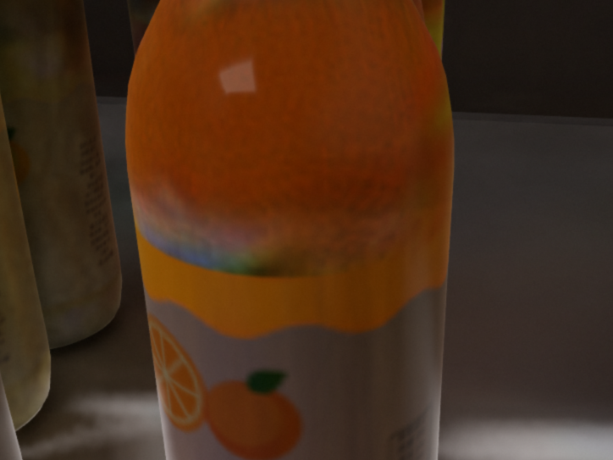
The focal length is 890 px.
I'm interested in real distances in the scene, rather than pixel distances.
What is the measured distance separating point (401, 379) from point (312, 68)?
0.07m

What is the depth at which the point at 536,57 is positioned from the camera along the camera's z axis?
2.243 ft

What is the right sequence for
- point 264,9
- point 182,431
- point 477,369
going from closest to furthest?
point 264,9, point 182,431, point 477,369

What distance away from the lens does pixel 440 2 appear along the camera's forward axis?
31.2 cm

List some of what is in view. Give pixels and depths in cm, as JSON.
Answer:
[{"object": "orange juice bottle", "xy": [279, 181], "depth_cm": 15.5}]

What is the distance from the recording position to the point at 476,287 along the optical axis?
16.64 inches

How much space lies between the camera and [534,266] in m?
0.44

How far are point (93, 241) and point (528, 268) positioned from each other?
21.0cm

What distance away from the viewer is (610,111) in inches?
27.15

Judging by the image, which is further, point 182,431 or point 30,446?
point 30,446

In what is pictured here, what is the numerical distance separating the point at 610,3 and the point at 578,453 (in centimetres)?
44.9

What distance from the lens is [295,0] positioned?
6.04 inches

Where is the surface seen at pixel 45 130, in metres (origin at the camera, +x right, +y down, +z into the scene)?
(-0.096, -0.037, 0.342)

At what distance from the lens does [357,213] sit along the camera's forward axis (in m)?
0.16

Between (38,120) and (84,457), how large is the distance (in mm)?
123

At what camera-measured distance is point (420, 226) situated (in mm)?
170

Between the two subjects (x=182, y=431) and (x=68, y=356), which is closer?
(x=182, y=431)

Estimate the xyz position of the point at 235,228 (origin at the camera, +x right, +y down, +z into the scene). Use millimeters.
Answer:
(-12, 0, 160)
